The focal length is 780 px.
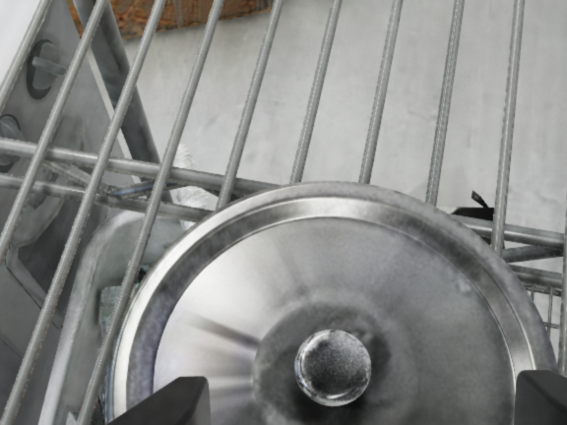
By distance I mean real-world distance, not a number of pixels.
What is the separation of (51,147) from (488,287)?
0.14 meters

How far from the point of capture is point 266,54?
0.26 meters

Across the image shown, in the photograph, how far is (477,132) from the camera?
1100mm

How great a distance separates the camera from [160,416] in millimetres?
90

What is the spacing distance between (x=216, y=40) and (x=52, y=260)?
541 millimetres

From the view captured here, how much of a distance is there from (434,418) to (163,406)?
91mm

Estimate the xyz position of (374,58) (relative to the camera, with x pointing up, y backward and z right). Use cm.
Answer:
(22.9, -116.5, 13.5)

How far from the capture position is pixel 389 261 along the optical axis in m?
0.19

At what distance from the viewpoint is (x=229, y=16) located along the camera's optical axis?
119.7cm

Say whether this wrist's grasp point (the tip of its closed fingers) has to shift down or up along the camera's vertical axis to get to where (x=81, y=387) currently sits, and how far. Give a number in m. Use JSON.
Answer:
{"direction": "down", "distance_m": 0.128}

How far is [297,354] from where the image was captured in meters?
0.17

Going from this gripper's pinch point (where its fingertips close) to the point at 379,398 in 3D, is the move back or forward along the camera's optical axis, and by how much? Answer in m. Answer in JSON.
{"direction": "forward", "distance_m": 0.061}

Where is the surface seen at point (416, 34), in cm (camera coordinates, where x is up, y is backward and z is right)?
(26.7, -118.3, 20.1)

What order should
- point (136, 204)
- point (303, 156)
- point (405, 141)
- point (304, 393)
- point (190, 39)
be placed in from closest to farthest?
point (304, 393), point (303, 156), point (136, 204), point (405, 141), point (190, 39)

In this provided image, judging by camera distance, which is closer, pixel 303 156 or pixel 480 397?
pixel 480 397

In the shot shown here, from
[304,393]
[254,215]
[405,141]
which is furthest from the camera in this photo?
[405,141]

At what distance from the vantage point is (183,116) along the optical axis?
0.24 metres

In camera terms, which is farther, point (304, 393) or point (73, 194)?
point (73, 194)

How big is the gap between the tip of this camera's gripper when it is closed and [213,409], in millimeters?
69

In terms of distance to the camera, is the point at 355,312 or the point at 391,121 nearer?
the point at 355,312

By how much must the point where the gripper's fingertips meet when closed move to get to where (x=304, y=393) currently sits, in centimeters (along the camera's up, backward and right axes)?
(-1.1, -5.6, -0.6)

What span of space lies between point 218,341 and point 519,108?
3.337ft

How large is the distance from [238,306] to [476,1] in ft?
3.70

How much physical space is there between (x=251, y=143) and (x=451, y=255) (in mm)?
925

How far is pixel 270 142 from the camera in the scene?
110.2 centimetres

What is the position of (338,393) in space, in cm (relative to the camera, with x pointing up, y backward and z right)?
(-3.7, -16.3, 1.1)

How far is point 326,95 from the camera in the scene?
1.14 meters
